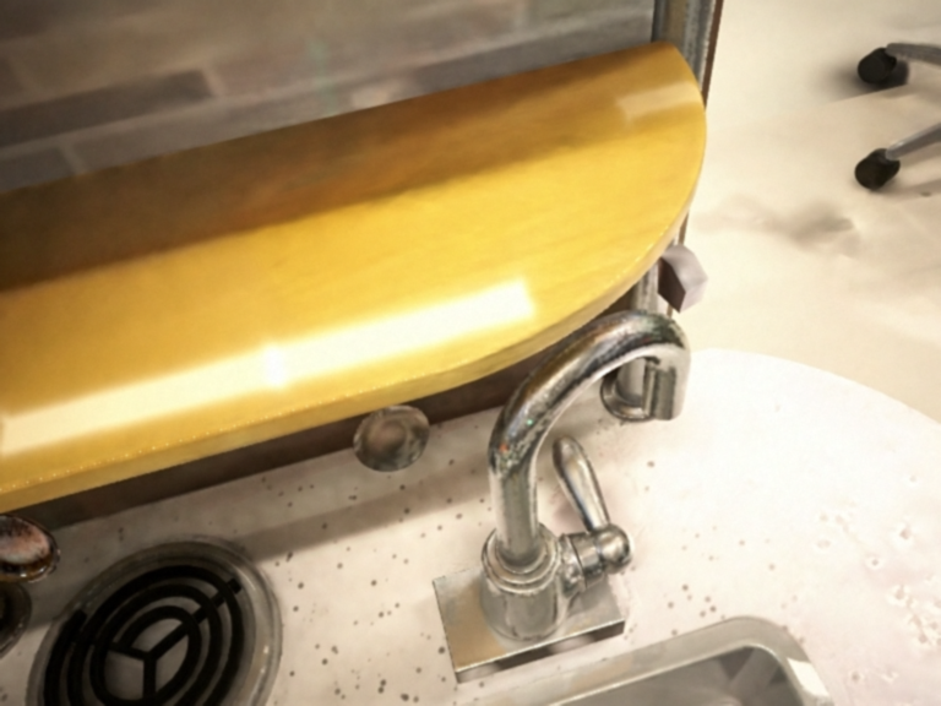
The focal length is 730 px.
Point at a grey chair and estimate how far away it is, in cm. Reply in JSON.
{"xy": [930, 137], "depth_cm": 135.7}
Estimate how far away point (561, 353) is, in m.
0.258
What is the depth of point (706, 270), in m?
1.332
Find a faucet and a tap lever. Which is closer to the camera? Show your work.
Faucet: at (587, 365), depth ≈ 25.6 cm
Tap lever: at (586, 493), depth ≈ 37.3 cm
Compare the depths: 25.6 < 37.3
Answer: faucet
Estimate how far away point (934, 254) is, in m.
1.304
